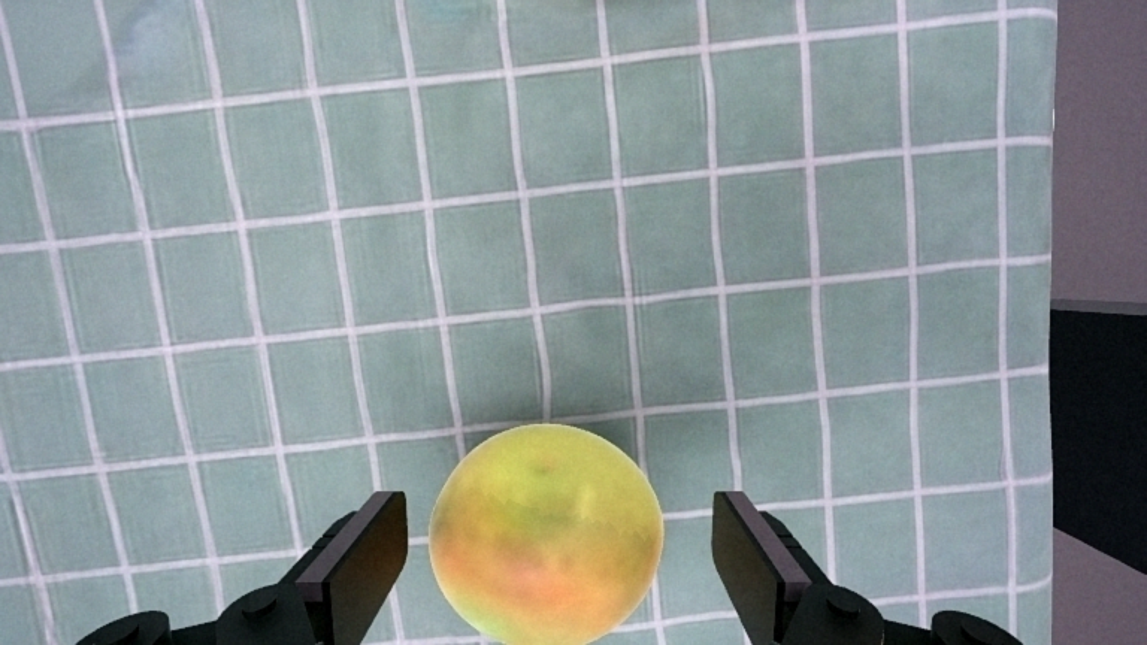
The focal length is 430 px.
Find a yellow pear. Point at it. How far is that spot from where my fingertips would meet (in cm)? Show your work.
Where the fingertips would meet: pixel (560, 510), depth ≈ 12.7 cm
Yellow pear: pixel (578, 509), depth ≈ 12.2 cm
Ahead = object depth - fingertip depth = 12.2 - 12.7 = -0.5 cm
Right of the fingertips ≈ 0.5 cm
Down from the fingertips ≈ -0.2 cm
Total distance = √(ahead² + right² + down²) = √((-0.5)² + 0.5² + (-0.2)²) = 0.7 cm
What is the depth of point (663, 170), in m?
0.17
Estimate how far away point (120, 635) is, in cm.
6.8
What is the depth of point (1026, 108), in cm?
17.1
